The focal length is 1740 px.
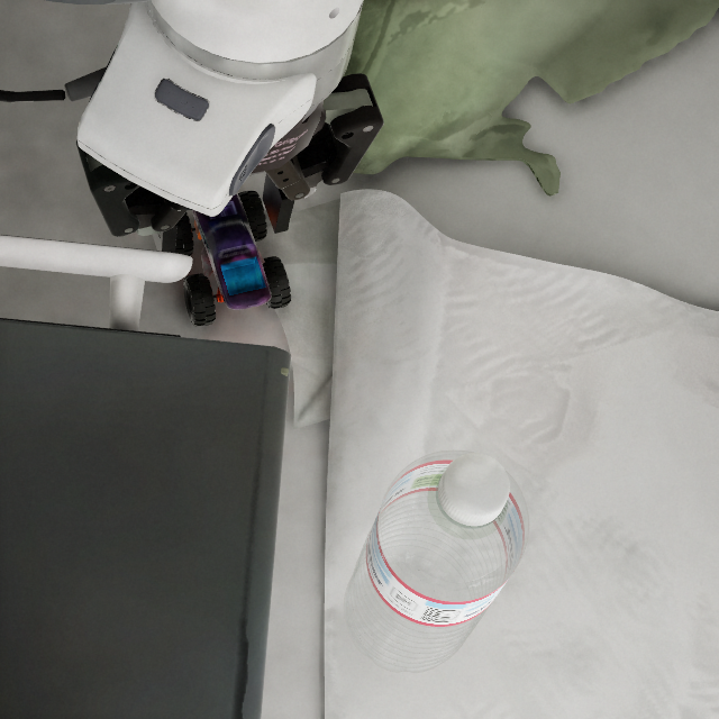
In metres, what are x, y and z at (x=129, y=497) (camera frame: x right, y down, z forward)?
(-0.086, 0.051, 0.650)

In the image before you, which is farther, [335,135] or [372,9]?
[372,9]

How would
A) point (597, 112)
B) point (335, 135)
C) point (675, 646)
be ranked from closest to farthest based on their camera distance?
point (335, 135) < point (675, 646) < point (597, 112)

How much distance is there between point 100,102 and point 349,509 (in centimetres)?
28.1

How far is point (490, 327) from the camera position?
0.891 metres

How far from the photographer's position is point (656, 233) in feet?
3.155

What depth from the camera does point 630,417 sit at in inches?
35.37

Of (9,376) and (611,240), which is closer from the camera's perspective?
(9,376)

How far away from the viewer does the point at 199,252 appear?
36.38 inches

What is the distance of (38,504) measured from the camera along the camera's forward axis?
64.4 cm

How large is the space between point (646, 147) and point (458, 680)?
329 mm

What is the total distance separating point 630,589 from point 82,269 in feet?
1.110

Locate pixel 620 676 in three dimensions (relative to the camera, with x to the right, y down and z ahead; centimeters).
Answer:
(12.8, 15.5, 85.1)

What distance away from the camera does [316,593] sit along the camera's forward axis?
0.856m

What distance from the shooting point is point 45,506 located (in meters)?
0.644

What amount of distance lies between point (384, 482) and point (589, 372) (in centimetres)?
12.5

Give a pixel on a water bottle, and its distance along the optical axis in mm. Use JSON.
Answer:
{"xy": [416, 544], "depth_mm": 697}

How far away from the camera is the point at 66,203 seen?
92.6 cm
